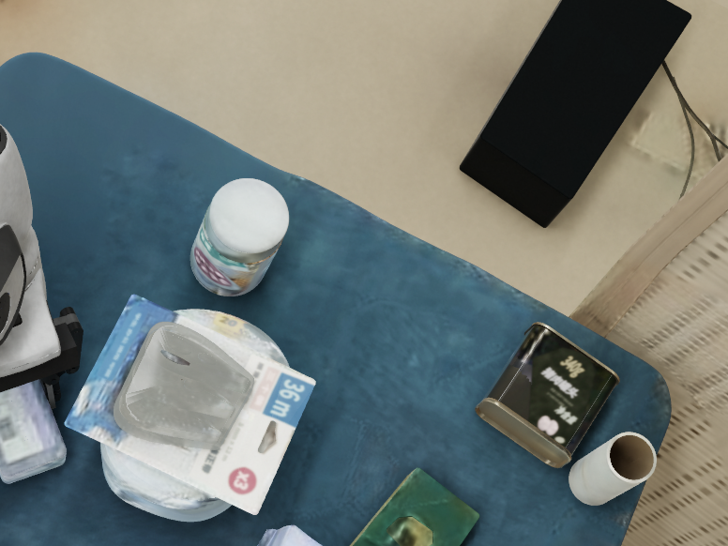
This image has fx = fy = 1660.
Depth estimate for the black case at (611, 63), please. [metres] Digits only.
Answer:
2.39
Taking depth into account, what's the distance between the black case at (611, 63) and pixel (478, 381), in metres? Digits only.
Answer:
0.99
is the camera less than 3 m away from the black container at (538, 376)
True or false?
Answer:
True.
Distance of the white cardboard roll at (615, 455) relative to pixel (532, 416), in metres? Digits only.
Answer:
0.09
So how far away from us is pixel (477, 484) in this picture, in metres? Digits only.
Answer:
1.49
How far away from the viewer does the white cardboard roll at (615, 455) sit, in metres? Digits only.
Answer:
1.49
